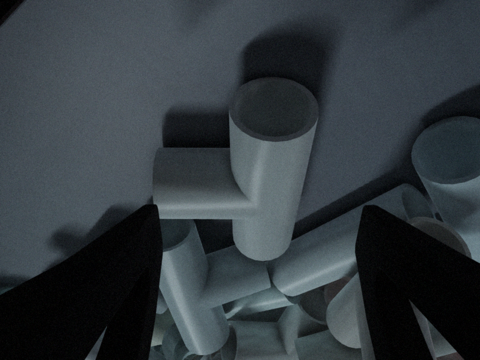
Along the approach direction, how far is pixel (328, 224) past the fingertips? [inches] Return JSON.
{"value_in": 2.4}
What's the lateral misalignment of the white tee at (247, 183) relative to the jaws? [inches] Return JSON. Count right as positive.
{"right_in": -0.1}
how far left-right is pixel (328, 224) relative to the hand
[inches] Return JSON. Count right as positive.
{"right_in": 1.3}
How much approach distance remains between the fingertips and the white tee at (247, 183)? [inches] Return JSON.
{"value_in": 1.0}
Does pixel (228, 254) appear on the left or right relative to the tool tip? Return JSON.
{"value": "left"}
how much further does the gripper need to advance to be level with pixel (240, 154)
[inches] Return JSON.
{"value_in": 0.9}
